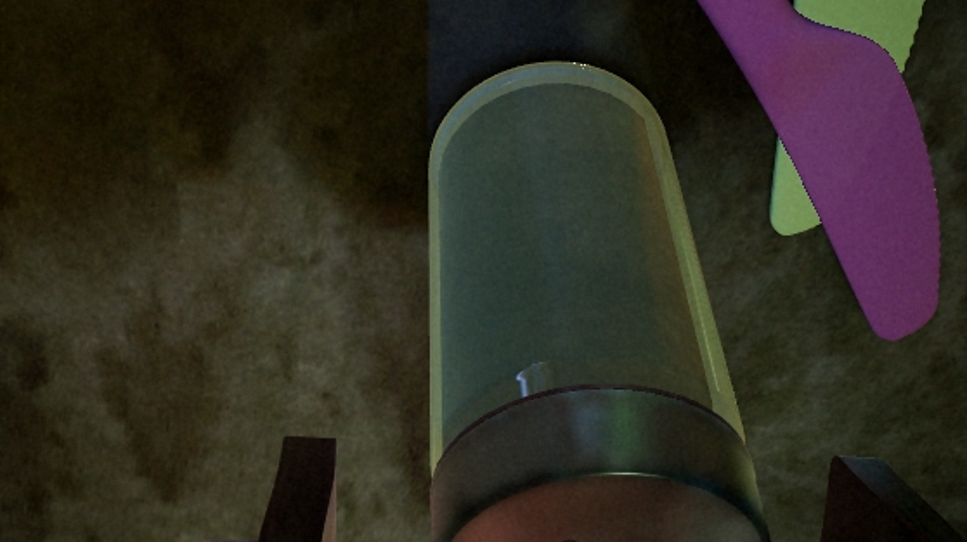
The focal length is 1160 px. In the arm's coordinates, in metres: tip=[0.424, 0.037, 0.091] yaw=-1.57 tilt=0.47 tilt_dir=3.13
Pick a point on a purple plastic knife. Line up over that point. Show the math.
Purple plastic knife: pixel (848, 141)
Going straight down, the gripper lands at: (537, 205)
Offset right in the image ~ 0.053 m
Offset up in the image ~ 0.020 m
Image right, in the arm's axes = (cos(yaw), sin(yaw)) = (cos(-1.57), sin(-1.57)) = (0.001, -1.000)
Image up, in the arm's axes = (-sin(yaw), cos(yaw)) = (1.000, 0.001)
Move = offset right * image right + offset up * image up = 0.053 * (0.001, -1.000) + 0.020 * (1.000, 0.001) = (0.020, -0.053) m
New position = tip + move = (0.424, 0.037) + (0.020, -0.053) = (0.444, -0.016) m
Length of the move = sqrt(0.020**2 + (-0.053)**2) = 0.057 m
Lined up before moving (within 0.02 m)? 0.057 >= 0.02, so no
